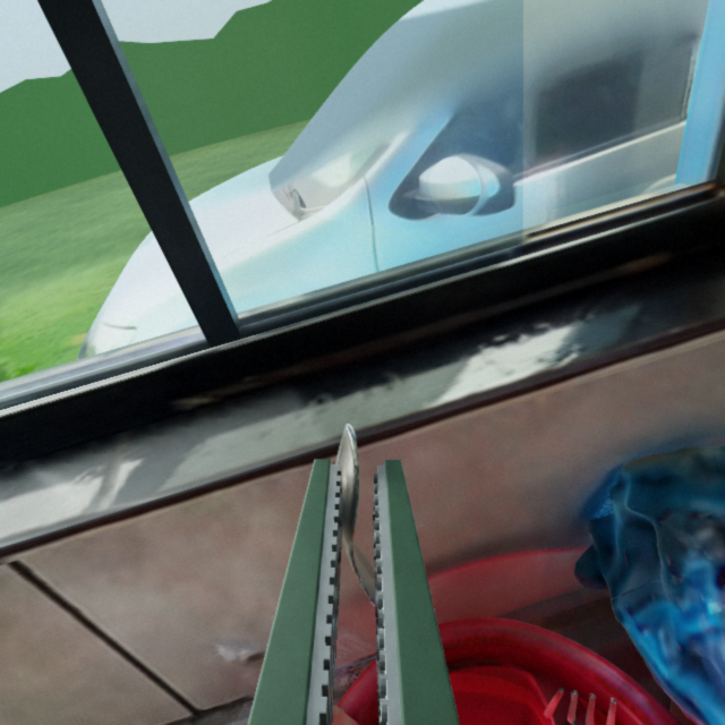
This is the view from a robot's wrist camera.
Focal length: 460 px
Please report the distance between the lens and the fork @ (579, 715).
202 mm.
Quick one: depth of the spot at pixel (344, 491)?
134 mm.
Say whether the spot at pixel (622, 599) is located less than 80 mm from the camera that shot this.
No.
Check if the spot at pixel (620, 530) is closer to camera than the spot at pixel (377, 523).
No.
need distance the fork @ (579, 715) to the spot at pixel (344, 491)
171 mm.
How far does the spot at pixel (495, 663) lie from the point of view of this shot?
234 mm.
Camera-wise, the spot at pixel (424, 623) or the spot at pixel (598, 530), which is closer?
The spot at pixel (424, 623).
